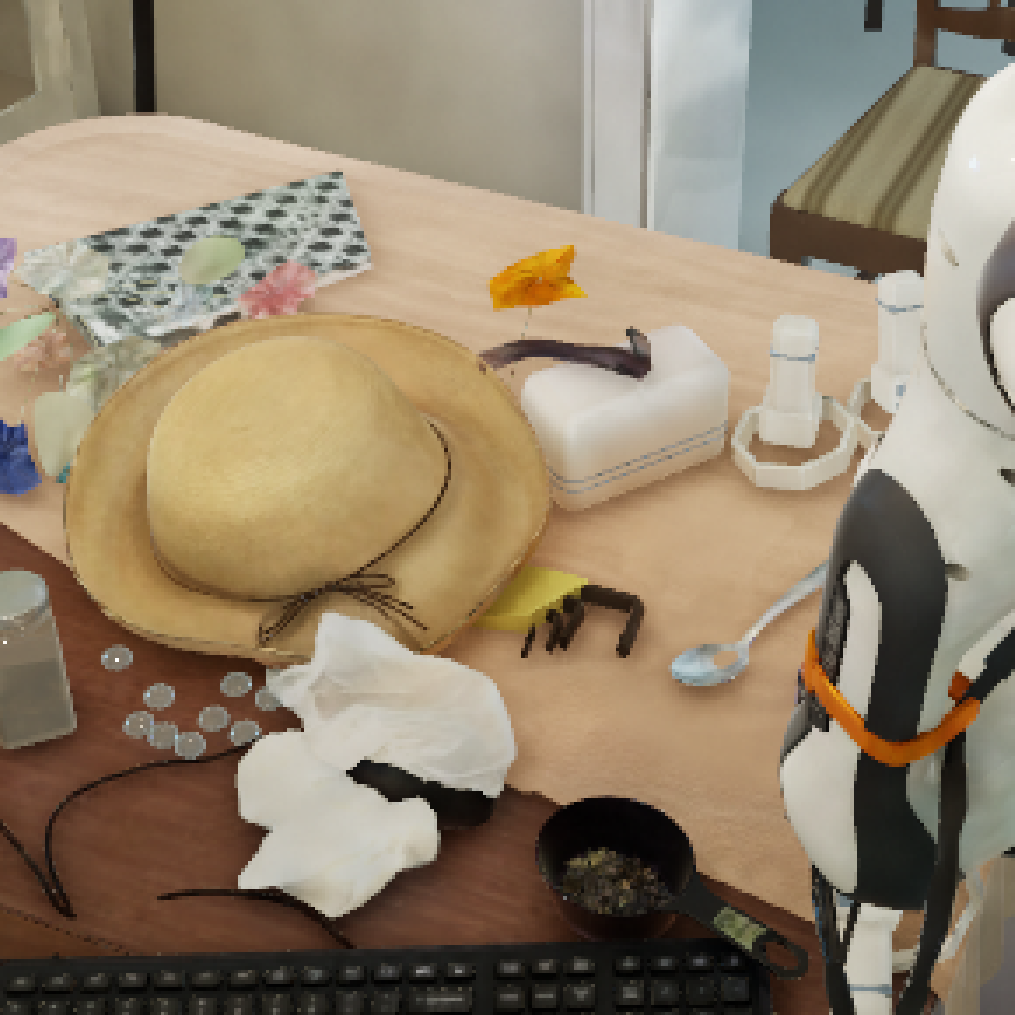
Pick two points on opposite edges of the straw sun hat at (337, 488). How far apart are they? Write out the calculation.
Real size ≈ 32.4 cm
Edge pixels: (66, 488), (553, 488)
Apparent size = 553 − 66 = 487 px
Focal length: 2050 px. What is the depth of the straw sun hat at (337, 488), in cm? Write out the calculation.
Depth = focal length × real size ÷ apparent size = 2050 × 32.4 ÷ 487 = 136.4 cm
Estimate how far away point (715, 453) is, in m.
1.50
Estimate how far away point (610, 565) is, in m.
1.41
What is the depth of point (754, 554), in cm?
142.8
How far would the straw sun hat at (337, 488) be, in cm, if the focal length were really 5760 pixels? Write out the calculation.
Depth = focal length × real size ÷ apparent size = 5760 × 32.4 ÷ 487 = 383.2 cm
